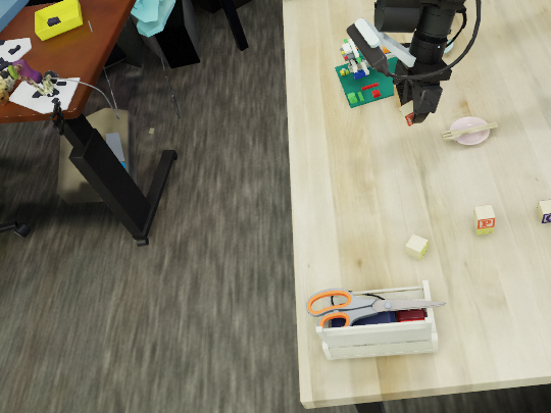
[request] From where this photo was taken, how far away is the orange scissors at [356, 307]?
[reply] About 88.3 cm.
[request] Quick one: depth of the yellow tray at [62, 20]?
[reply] About 205.1 cm.
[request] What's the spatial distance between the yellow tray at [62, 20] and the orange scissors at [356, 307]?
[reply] About 173.1 cm.
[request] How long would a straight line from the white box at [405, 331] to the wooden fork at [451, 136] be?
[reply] About 50.0 cm.
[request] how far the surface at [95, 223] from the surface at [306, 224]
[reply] About 161.0 cm.
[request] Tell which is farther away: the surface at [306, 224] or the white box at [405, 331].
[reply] The surface at [306, 224].
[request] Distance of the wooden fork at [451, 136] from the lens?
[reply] About 111.4 cm.
